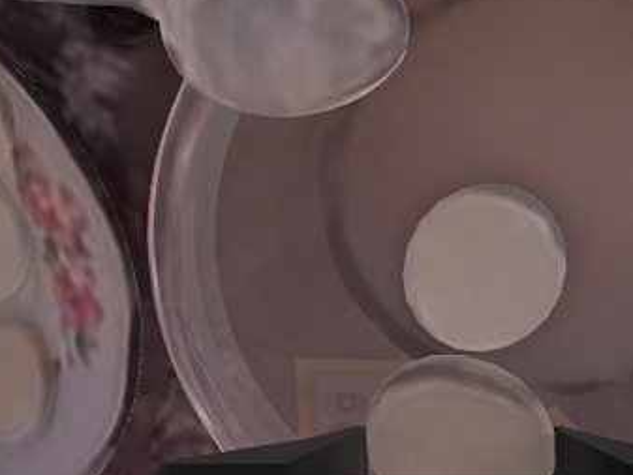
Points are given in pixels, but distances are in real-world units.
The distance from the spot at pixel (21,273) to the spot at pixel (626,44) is 20 cm.
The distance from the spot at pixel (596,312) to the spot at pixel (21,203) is 18 cm.
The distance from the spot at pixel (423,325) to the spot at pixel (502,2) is 10 cm.
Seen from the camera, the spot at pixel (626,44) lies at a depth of 23 cm.
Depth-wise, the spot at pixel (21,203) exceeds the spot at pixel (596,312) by 5 cm.
